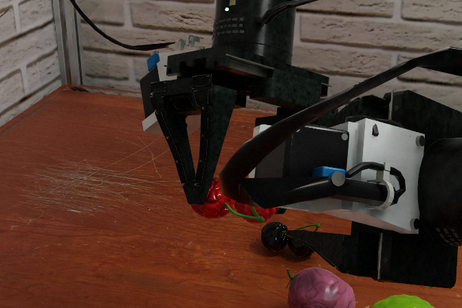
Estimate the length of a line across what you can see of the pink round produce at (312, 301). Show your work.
Actual size ≈ 5.8 cm
Opposite edges: (287, 301), (355, 301)
Apparent size = 355 - 287 = 68 px
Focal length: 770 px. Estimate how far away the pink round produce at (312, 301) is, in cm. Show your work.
Distance from the camera = focal length * actual size / apparent size = 770 * 5.8 / 68 = 65.7 cm
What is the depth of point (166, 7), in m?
1.17
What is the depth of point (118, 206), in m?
0.88
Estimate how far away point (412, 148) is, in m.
0.39
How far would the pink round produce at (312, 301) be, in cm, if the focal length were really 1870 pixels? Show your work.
Distance from the camera = focal length * actual size / apparent size = 1870 * 5.8 / 68 = 159.5 cm
